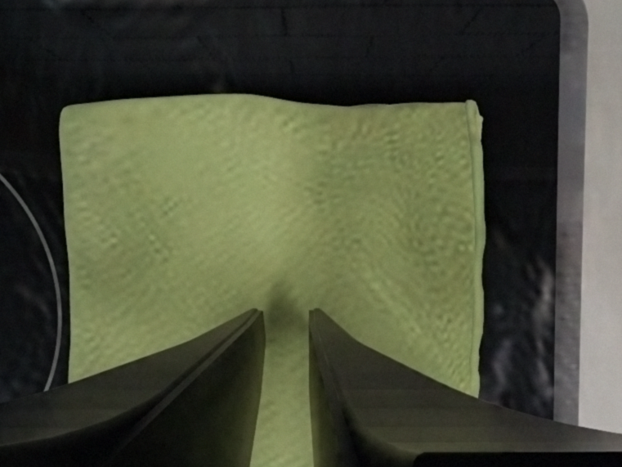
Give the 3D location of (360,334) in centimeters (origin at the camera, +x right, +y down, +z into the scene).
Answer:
(1.2, 2.5, 11.3)

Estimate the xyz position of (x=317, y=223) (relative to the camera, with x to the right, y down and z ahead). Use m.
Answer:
(0.002, -0.002, 0.115)

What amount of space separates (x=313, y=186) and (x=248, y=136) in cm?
2.0

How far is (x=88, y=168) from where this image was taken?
0.108 meters

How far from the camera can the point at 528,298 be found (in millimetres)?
125

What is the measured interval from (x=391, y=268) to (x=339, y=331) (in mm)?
47

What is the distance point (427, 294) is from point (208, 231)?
0.057 metres

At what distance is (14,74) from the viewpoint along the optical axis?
0.122m

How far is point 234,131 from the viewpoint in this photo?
0.111 meters

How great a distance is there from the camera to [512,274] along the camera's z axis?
125 mm

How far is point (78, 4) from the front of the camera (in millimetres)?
121

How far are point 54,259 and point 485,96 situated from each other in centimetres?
12.4

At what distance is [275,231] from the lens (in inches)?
4.51

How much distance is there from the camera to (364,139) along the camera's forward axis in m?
0.107

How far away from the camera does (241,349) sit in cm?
7.5

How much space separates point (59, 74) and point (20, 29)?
0.015 meters

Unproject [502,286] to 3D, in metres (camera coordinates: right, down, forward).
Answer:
(0.052, 0.014, 0.125)

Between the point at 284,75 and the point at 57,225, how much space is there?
2.88 inches
